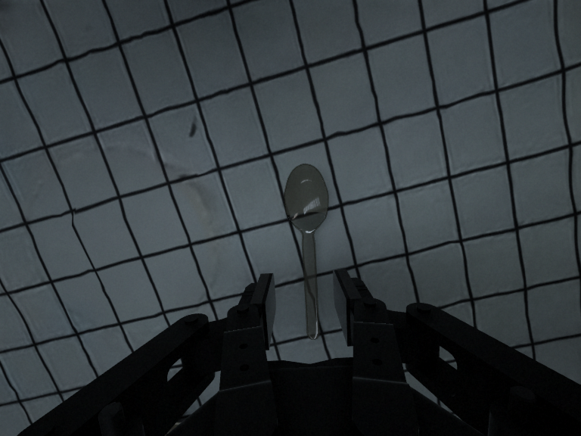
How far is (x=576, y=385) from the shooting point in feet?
0.22

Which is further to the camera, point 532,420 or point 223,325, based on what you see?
point 223,325

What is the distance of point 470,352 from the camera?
0.08m

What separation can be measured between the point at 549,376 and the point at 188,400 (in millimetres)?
105

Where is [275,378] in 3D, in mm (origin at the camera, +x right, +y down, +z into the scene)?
(-4, 43, 76)

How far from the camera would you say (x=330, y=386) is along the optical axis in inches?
2.82

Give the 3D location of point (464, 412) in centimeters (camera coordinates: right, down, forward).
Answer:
(5.2, 5.8, 8.4)

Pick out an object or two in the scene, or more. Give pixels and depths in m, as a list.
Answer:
- grey spoon (307, 201): 0.195 m

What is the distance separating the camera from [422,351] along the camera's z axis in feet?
0.33

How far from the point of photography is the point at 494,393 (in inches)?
2.91

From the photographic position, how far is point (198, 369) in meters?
0.10

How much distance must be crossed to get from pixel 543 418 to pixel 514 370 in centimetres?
1.0

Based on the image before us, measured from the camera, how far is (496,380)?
73 millimetres

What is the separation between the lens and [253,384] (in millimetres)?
63

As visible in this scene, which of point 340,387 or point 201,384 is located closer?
point 340,387

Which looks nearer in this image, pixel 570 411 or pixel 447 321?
pixel 570 411

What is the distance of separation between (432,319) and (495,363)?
23mm
